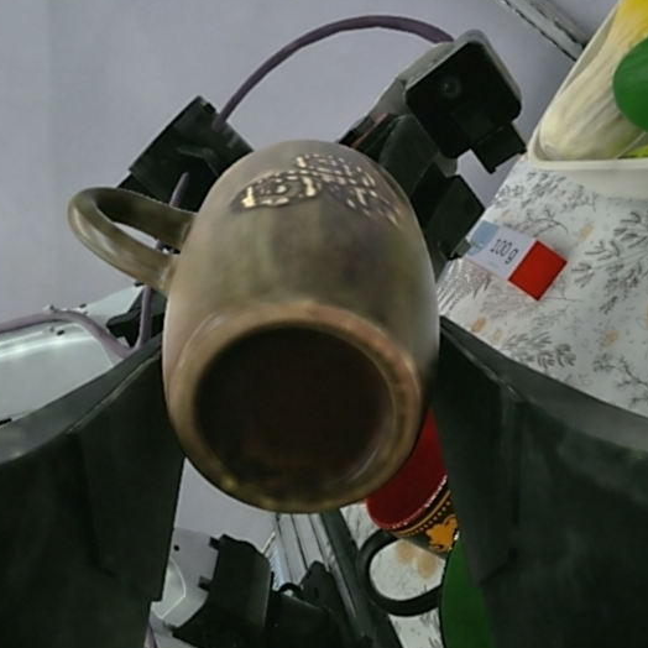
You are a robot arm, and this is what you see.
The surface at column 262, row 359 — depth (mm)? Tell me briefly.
I'd say 91 mm.
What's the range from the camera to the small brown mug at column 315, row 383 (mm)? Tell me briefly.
The small brown mug at column 315, row 383 sits about 93 mm away.
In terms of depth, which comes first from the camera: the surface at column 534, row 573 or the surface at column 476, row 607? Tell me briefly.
The surface at column 534, row 573, it seems.
